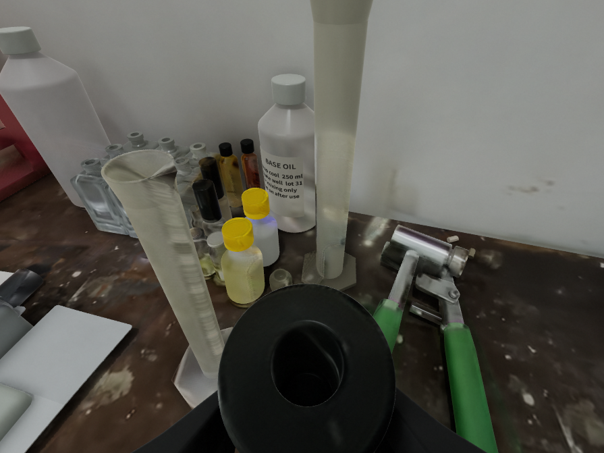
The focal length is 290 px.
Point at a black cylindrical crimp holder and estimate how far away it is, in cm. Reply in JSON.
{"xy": [307, 375], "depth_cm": 8.8}
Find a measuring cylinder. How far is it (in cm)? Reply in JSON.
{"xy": [341, 57], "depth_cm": 13.2}
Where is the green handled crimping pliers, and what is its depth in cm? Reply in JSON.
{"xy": [432, 273], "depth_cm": 23.2}
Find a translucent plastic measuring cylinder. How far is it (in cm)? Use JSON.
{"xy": [167, 230], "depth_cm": 10.7}
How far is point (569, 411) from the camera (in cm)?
17.7
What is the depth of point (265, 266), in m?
0.256
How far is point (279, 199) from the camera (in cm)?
26.3
